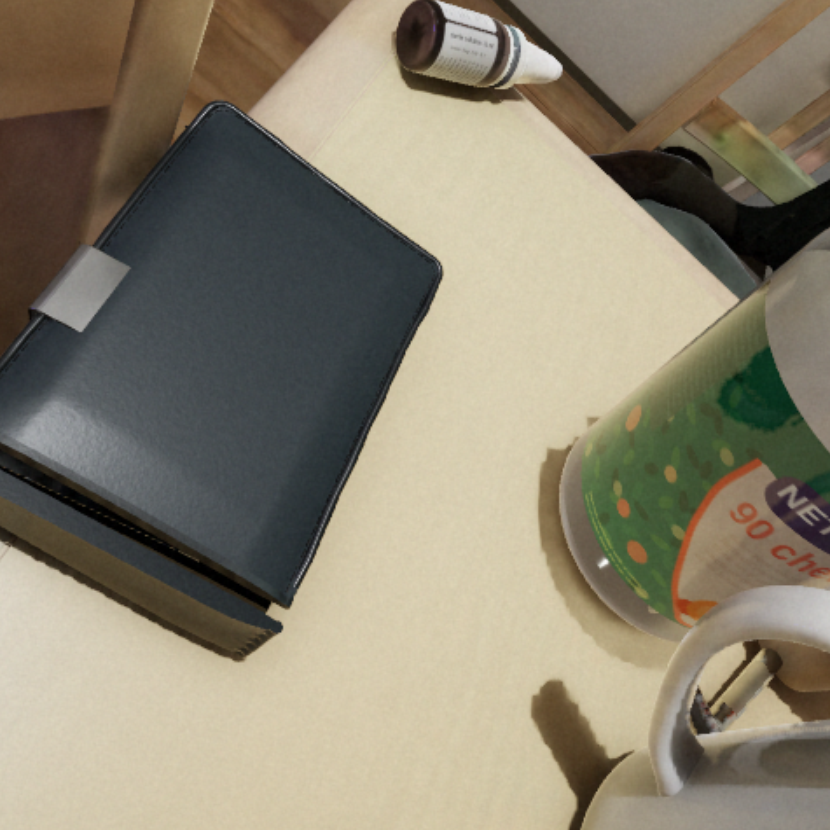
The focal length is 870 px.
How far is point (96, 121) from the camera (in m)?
0.197
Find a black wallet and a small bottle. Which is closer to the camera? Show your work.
Black wallet: pixel (219, 446), depth ≈ 19.8 cm
Small bottle: pixel (456, 51), depth ≈ 31.7 cm
Compare the depths: 19.8 < 31.7
Answer: black wallet
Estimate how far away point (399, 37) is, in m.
0.326
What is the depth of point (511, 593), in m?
0.260
